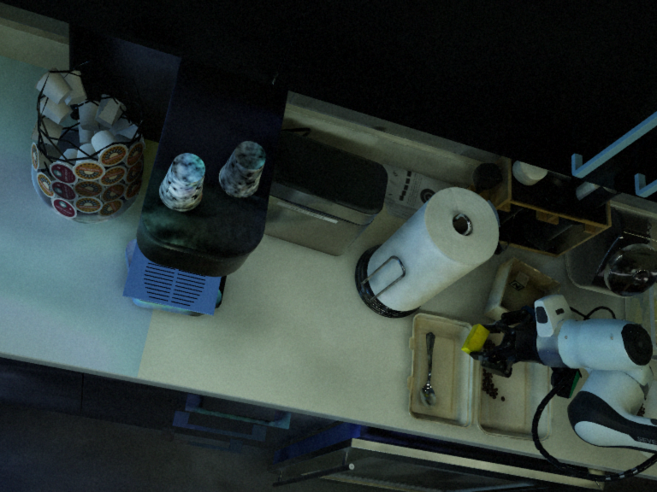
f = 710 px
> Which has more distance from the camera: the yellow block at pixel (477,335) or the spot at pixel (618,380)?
the yellow block at pixel (477,335)
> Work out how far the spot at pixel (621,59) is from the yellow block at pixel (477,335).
2.5ft
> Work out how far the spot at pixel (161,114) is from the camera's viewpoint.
4.5ft
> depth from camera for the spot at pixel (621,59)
2.5ft
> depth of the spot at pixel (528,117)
2.9ft
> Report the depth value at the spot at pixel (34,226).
4.4ft
